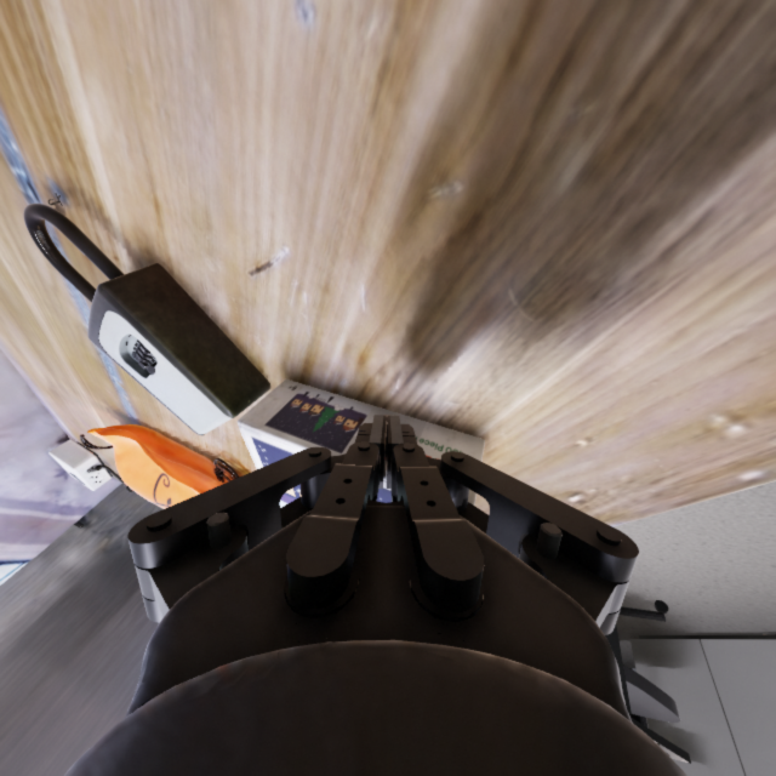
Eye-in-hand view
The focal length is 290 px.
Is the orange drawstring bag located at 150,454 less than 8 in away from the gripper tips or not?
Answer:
no
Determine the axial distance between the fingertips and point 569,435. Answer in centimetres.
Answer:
0.8
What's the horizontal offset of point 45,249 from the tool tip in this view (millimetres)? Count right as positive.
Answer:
-243
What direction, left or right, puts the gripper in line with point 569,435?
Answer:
right
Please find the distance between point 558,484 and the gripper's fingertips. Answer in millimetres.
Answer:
122
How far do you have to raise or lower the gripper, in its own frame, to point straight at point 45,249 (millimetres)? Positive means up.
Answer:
107
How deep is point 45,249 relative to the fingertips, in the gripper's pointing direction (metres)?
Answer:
0.082
